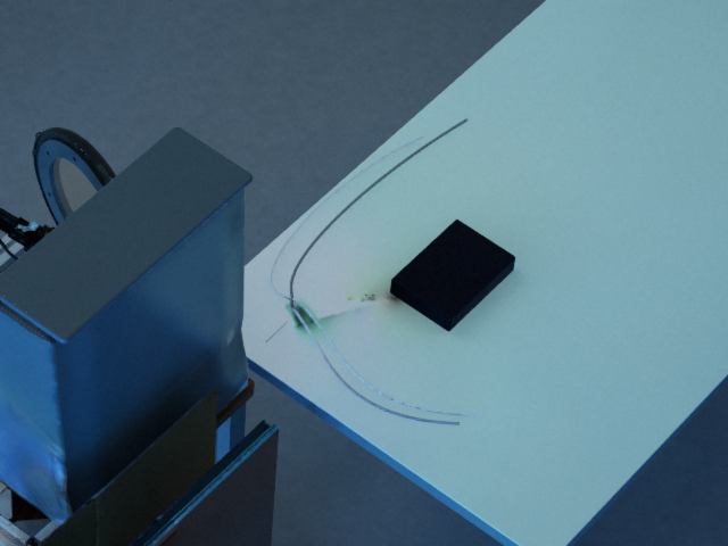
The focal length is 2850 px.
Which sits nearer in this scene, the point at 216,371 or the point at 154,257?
the point at 154,257

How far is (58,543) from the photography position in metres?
3.913

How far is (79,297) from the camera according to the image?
3741mm

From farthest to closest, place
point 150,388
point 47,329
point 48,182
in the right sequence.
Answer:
1. point 48,182
2. point 150,388
3. point 47,329

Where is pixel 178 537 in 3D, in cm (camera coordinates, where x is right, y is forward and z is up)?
(-25.6, 391.7, -36.4)

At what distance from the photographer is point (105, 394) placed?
387.6 centimetres

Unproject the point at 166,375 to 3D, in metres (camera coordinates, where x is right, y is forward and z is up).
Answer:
(-0.277, 4.003, -0.145)

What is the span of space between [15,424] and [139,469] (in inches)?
7.56

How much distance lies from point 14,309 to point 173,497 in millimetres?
539

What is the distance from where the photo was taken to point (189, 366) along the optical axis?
4.048 metres

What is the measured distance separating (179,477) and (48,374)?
0.429 meters

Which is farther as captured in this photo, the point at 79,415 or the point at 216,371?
the point at 216,371

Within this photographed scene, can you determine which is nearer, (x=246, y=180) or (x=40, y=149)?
(x=246, y=180)

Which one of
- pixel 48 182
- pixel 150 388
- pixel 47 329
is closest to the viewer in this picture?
pixel 47 329

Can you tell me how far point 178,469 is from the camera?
4.111 metres

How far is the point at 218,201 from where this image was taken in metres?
3.859

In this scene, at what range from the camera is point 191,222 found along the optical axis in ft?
12.577

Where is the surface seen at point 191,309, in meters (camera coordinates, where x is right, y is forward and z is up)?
(-0.240, 3.960, -0.051)

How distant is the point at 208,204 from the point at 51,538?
50.5 centimetres

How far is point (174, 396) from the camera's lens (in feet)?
13.347

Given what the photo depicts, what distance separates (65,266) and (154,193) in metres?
0.173

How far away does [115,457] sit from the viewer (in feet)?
13.160

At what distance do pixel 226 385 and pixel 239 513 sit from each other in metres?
0.213
